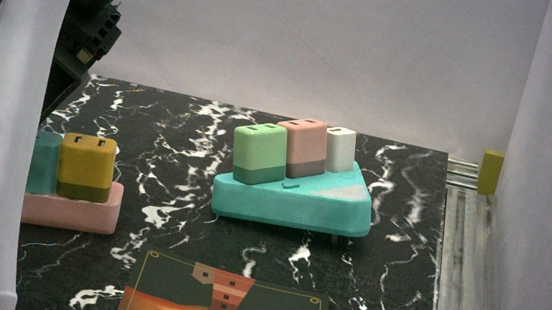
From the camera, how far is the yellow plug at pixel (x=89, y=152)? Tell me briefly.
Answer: Approximately 0.820 m.
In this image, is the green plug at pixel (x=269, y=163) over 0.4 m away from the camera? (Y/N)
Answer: Y.
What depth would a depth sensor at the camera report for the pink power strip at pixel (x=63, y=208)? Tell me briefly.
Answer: It's about 0.838 m away.
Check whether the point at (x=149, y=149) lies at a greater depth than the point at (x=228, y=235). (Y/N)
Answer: Y.
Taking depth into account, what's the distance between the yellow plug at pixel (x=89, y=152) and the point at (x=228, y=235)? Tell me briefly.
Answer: approx 0.139 m
